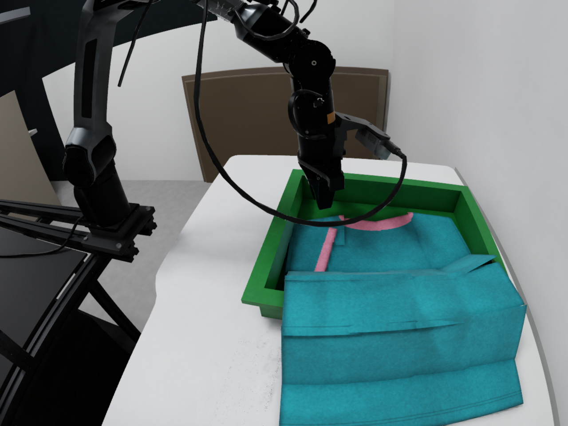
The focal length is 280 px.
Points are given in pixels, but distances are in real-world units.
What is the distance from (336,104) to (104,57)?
4.781ft

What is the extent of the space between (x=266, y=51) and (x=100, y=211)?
0.36 m

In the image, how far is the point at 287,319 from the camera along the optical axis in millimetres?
278

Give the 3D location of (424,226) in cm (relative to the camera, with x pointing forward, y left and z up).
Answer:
(44.5, -24.9, -2.4)

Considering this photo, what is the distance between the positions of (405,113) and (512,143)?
2.802ft

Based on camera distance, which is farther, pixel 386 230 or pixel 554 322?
pixel 386 230

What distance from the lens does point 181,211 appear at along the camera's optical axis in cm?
180.7

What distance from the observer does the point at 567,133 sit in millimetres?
225

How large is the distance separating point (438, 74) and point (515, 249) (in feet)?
2.05

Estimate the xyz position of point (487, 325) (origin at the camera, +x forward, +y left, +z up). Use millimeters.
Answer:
(241, -235, -130)

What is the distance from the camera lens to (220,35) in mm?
1400

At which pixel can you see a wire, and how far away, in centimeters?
(1, 256), 43.3 centimeters

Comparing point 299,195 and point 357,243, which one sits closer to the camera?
point 357,243

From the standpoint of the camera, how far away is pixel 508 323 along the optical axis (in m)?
0.23

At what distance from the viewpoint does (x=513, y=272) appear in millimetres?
361

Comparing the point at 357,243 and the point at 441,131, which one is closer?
the point at 357,243

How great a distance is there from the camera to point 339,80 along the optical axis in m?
1.46

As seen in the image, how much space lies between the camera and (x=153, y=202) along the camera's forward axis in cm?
192.3
